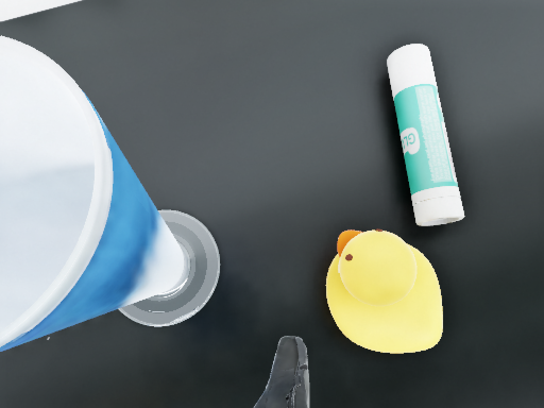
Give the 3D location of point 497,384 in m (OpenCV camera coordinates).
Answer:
(0.093, 0.074, 0.165)

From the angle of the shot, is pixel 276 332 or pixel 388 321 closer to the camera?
pixel 388 321

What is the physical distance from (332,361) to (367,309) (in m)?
0.033

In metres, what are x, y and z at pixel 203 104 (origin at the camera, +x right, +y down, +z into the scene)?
(-0.034, -0.049, 0.197)

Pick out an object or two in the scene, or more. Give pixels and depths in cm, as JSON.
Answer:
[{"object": "yellow rubber duck", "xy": [388, 311], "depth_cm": 15.0}]

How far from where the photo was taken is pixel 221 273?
0.177m

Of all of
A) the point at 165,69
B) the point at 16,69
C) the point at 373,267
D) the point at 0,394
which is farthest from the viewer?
the point at 165,69

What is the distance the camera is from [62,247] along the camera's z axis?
125 mm

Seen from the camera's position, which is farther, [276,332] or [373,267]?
[276,332]

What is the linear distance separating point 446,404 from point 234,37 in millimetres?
194

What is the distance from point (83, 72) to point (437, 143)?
0.567 ft

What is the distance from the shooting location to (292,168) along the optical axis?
0.618 ft

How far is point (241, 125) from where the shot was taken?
7.64 inches

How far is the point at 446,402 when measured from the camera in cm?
16.3

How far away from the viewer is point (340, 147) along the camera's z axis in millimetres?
191

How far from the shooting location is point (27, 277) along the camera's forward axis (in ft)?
0.349

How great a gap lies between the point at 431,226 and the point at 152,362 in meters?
0.135

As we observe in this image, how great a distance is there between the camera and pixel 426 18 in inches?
8.15
